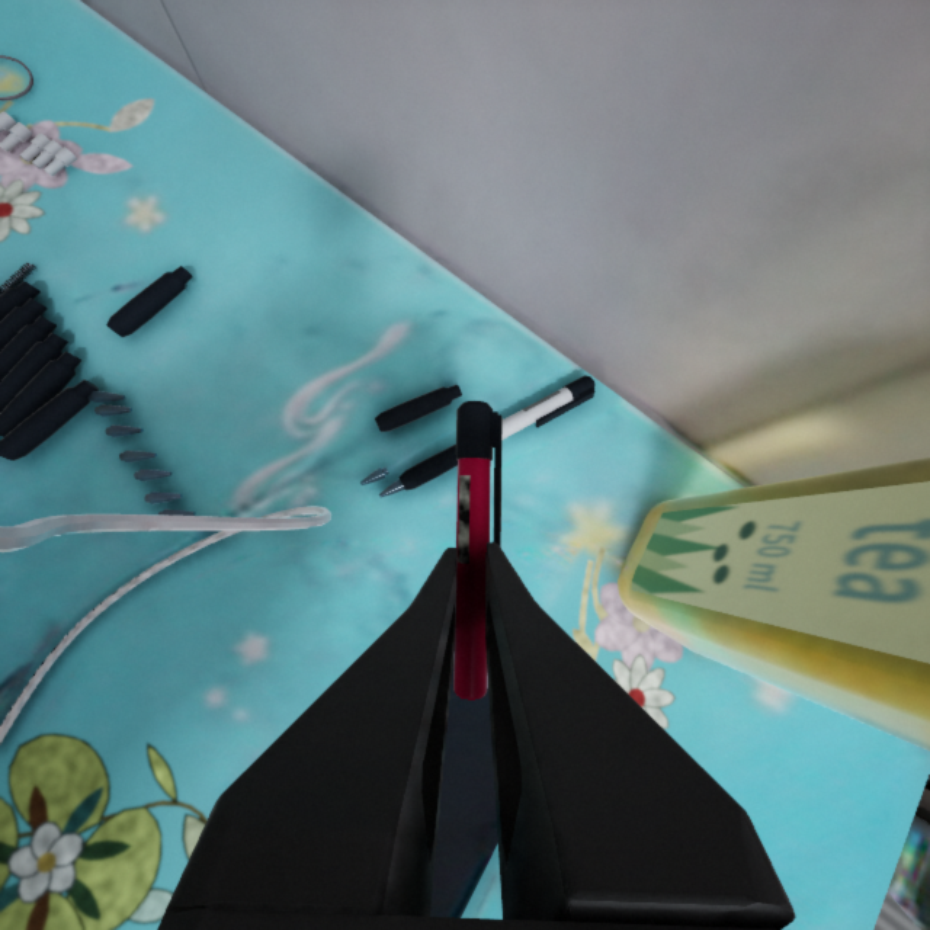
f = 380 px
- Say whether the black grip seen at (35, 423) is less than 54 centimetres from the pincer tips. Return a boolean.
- true
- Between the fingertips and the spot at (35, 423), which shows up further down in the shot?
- the fingertips
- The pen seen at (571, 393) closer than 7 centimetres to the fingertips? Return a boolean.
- false
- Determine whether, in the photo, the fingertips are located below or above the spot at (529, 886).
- above
